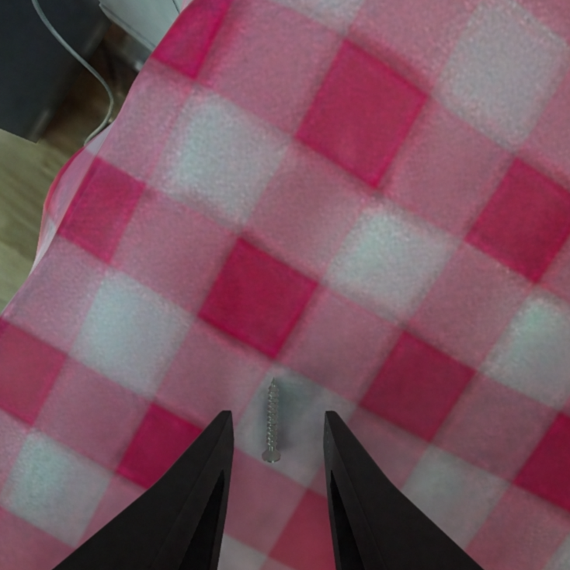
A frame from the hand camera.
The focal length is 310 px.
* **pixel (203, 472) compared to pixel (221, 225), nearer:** pixel (203, 472)
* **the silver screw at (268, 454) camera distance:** 4 inches
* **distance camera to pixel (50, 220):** 5 inches
